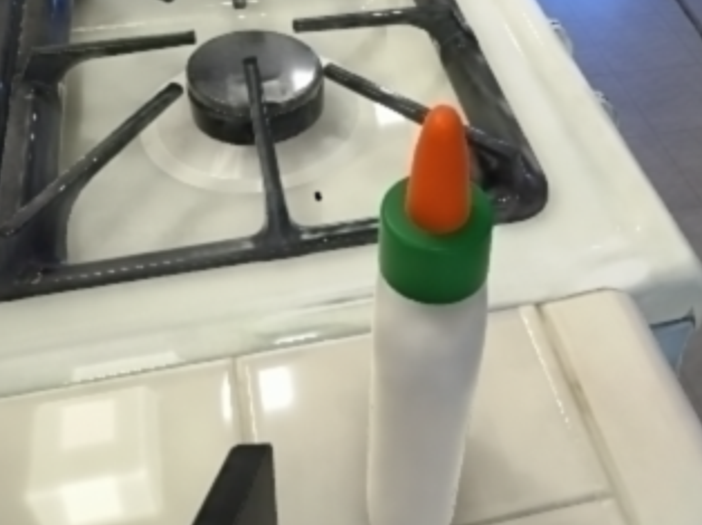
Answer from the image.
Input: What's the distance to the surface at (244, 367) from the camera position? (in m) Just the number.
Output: 0.312
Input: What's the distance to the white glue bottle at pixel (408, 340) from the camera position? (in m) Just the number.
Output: 0.193
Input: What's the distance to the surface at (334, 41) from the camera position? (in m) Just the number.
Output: 0.504
